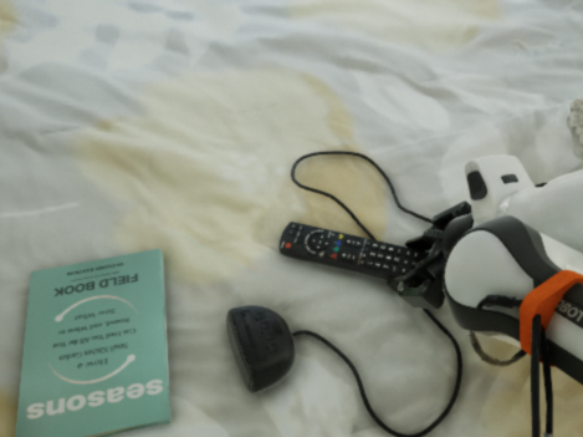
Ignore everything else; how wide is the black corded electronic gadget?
about 7 cm
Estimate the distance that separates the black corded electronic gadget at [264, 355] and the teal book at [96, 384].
about 19 cm
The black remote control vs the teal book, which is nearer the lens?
the teal book
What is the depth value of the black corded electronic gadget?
about 72 cm
